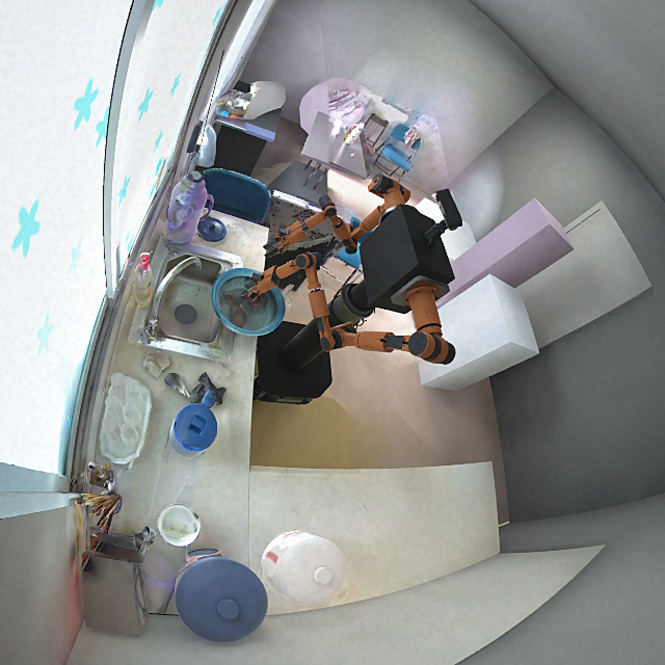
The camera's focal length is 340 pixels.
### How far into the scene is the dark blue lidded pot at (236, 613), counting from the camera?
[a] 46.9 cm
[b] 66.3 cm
b

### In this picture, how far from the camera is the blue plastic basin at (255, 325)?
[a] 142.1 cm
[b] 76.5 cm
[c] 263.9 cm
a

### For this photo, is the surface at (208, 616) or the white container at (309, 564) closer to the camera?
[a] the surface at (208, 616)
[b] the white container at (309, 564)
a

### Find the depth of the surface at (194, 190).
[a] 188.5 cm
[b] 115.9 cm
b

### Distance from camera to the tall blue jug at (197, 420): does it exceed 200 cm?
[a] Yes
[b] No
b

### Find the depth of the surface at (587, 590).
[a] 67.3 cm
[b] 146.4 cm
a

